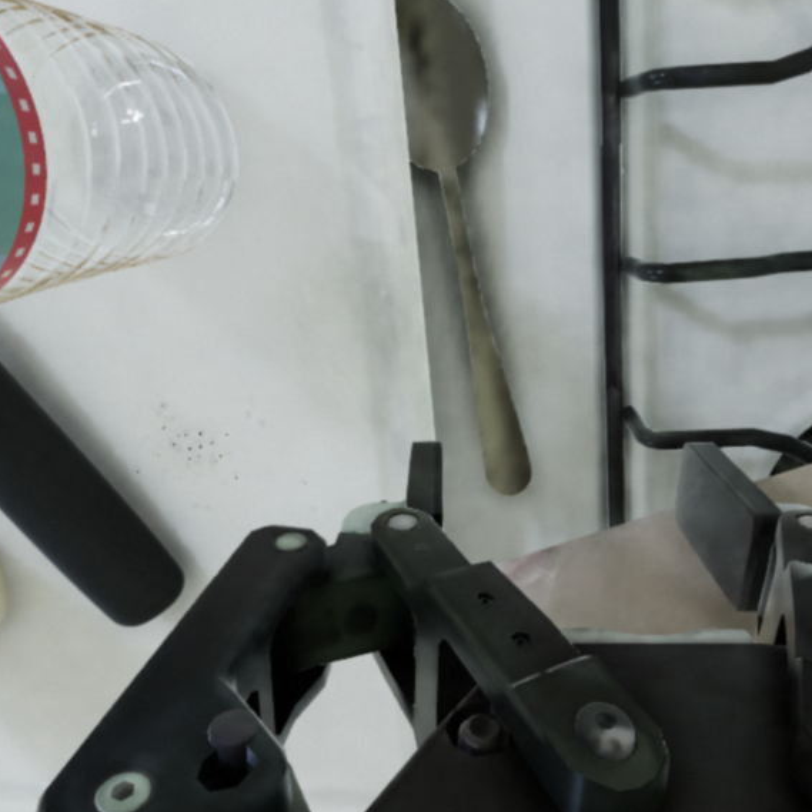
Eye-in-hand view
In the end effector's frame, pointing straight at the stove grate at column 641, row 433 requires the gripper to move down.
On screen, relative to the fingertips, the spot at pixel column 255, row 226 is higher.
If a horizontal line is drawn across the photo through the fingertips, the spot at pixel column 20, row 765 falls below it.
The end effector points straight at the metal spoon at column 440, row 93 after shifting 3 cm left and 9 cm up.
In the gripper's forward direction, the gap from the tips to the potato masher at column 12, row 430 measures 5 cm.
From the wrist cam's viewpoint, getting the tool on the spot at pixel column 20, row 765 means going down.
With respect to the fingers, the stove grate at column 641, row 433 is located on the right.
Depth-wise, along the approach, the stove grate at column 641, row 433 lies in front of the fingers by 7 cm.
